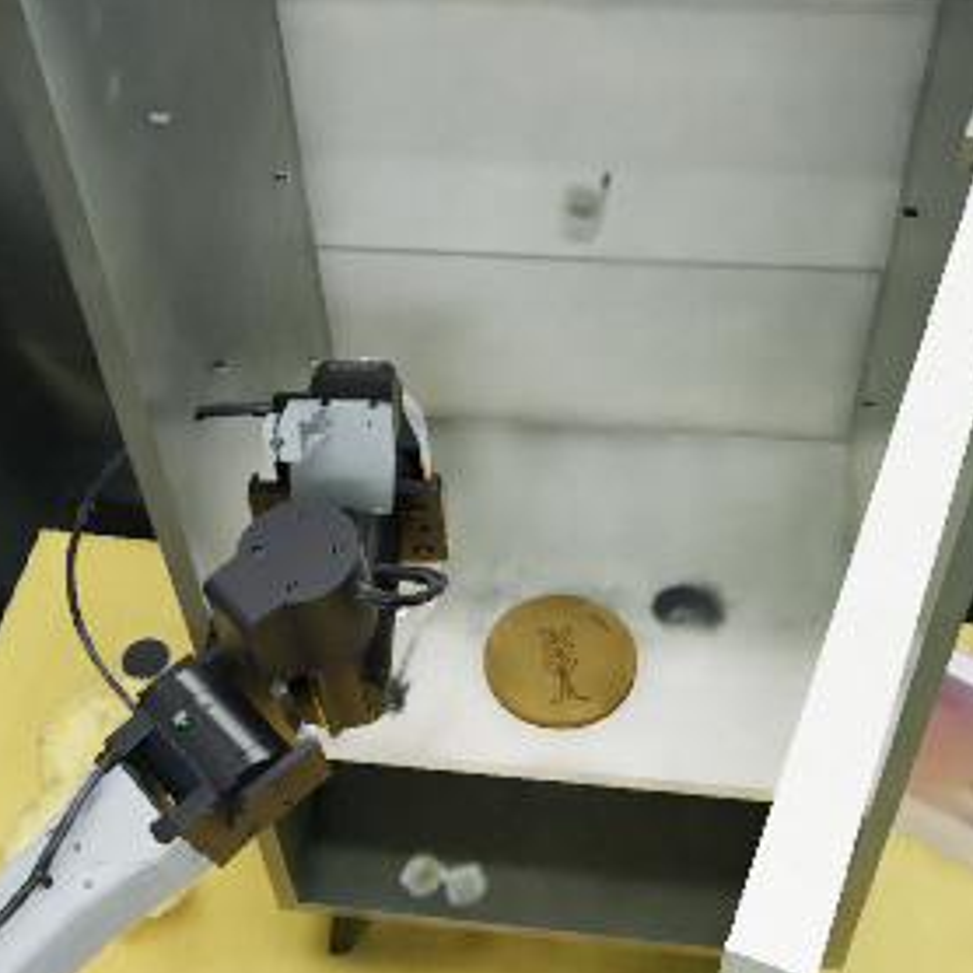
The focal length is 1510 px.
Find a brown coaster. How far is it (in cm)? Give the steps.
Position in the image: (530, 663)
Endpoints: (483, 663), (637, 663)
Apparent span = 637 - 483 = 154 px
Real span ~ 9.7 cm
Depth = focal length * real span / apparent span = 1510 * 9.7 / 154 = 95.1 cm
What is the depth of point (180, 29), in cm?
70.1
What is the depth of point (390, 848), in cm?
110.1
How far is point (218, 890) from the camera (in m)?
1.23
